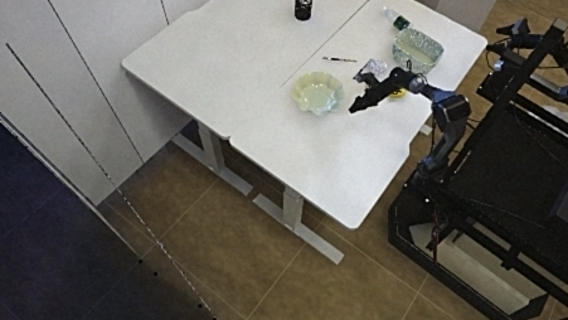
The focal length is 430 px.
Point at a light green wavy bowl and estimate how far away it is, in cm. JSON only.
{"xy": [324, 93], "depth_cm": 180.0}
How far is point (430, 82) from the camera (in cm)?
188.9
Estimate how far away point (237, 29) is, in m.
1.946
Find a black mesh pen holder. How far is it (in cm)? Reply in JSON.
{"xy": [302, 10], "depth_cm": 204.6}
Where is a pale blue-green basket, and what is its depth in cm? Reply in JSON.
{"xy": [408, 49], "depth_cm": 197.7}
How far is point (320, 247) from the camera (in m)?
2.190
